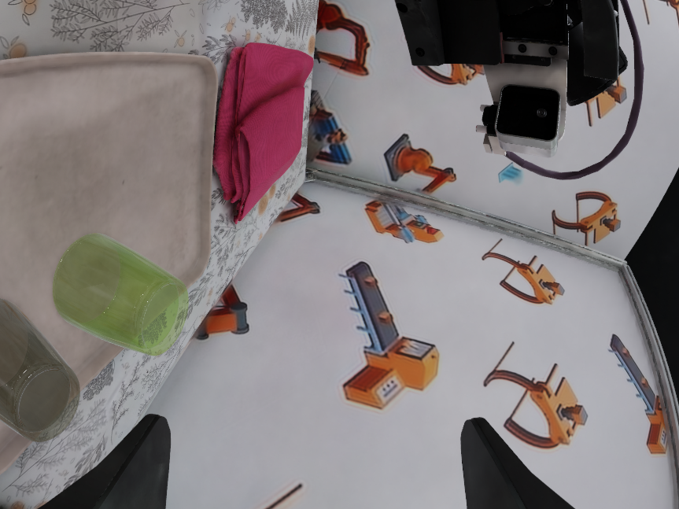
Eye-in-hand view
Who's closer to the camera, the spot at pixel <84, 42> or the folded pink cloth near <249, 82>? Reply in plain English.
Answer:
the spot at pixel <84, 42>
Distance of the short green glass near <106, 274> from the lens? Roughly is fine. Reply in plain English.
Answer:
It's about 8 inches away.
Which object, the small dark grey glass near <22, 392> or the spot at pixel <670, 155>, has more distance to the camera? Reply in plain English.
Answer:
The farther one is the spot at pixel <670, 155>.
